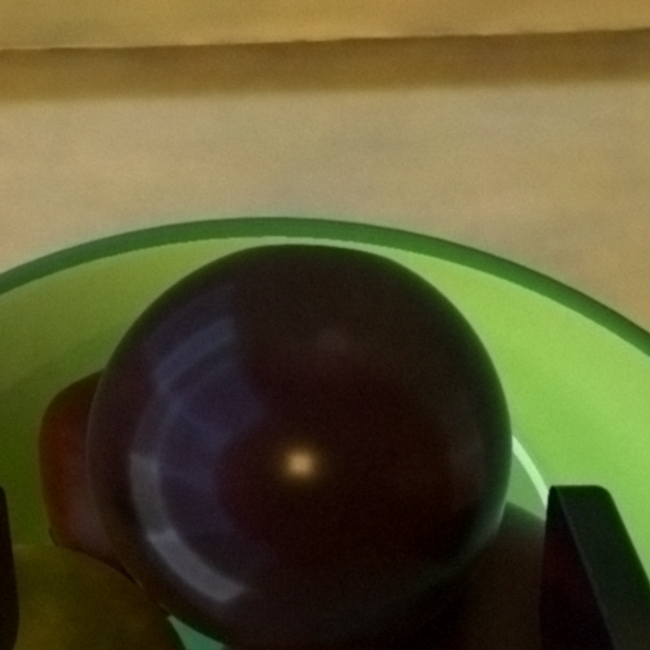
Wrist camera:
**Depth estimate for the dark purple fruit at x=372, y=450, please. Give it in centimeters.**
13.9 cm

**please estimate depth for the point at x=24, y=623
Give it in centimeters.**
16.2 cm

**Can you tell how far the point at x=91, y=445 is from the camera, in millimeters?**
151 mm

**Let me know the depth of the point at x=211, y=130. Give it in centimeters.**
21.5 cm

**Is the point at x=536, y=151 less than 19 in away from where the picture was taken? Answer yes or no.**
yes

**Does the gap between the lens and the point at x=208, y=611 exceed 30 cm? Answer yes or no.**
no

